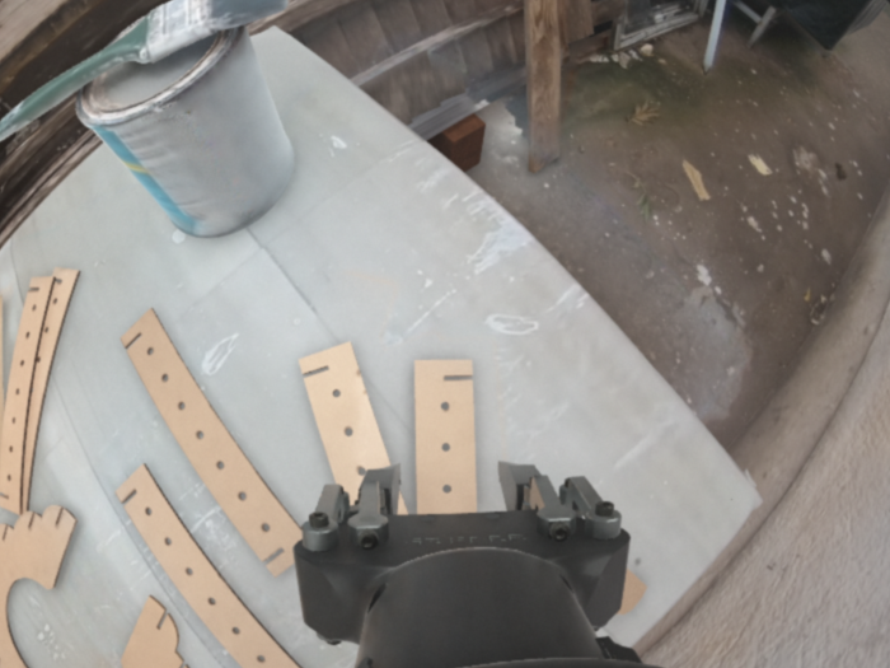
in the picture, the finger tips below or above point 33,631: above
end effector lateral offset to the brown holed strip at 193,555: left by 16.0 centimetres
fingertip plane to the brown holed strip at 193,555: 1.4 centimetres
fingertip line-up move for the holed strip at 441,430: left by 0.2 centimetres / up by 1.3 centimetres
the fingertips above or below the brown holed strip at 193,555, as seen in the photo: above
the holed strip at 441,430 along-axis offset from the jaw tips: 3.3 centimetres
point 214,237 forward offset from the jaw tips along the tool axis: 7.0 centimetres
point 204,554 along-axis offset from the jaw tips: 1.5 centimetres
